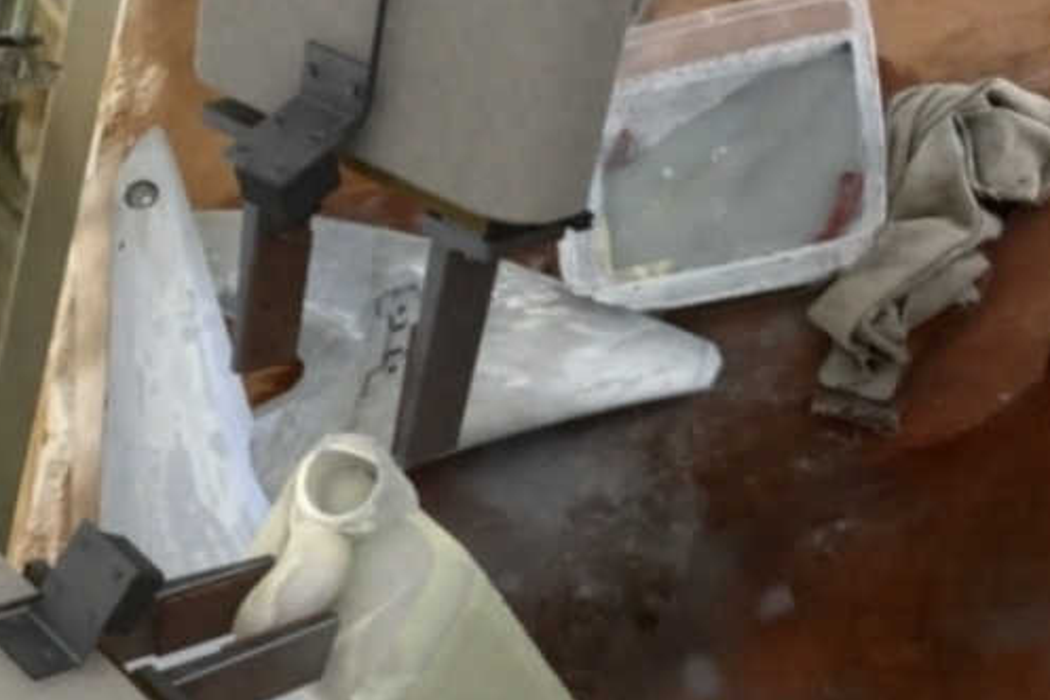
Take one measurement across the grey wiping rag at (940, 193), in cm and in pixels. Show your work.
Real size: about 16.3 cm
Edges: (827, 338), (1023, 88)
Apparent size = sqrt((1023 - 827)^2 + (338 - 88)^2) = 318 px
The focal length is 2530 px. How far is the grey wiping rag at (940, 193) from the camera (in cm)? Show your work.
Distance from the camera = focal length * real size / apparent size = 2530 * 16.3 / 318 = 129.7 cm
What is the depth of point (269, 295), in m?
0.840
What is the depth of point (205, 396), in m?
1.431
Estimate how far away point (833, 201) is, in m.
1.358
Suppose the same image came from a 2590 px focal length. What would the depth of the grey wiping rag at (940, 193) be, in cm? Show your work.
Distance from the camera = focal length * real size / apparent size = 2590 * 16.3 / 318 = 132.8 cm
